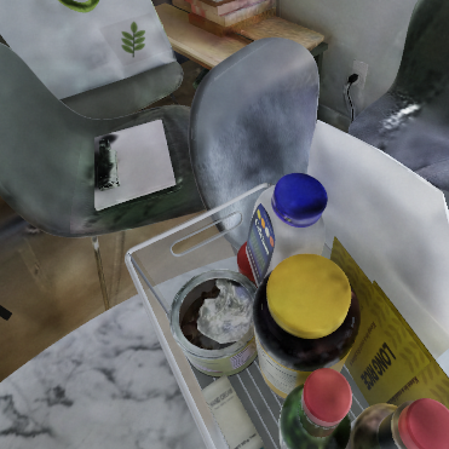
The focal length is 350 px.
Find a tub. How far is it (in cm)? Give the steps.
Pixel: (222, 323)
Edges: (212, 269), (214, 377)
Span in pixels = sqrt((214 - 212)^2 + (377 - 269)^2) = 108 px
Actual span: about 10.2 cm
Distance from the camera = focal length * actual span / span in pixels = 350 * 10.2 / 108 = 33.1 cm
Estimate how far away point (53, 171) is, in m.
0.885
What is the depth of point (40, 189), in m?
0.808
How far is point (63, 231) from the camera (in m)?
0.778
